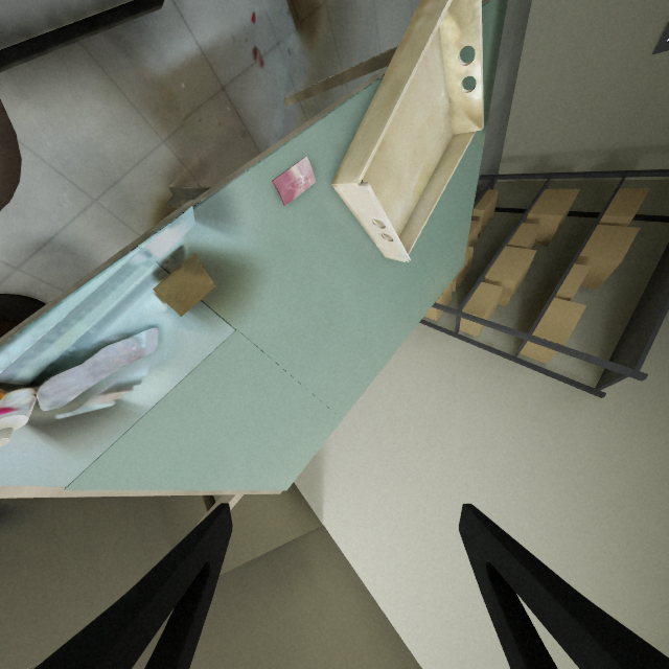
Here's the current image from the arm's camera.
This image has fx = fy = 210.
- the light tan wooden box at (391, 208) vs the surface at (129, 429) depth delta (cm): 16.0
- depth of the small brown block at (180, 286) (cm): 25.7
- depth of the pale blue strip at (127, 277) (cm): 22.2
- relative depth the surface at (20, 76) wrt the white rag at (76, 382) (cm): 31.4
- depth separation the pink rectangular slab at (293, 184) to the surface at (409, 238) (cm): 19.5
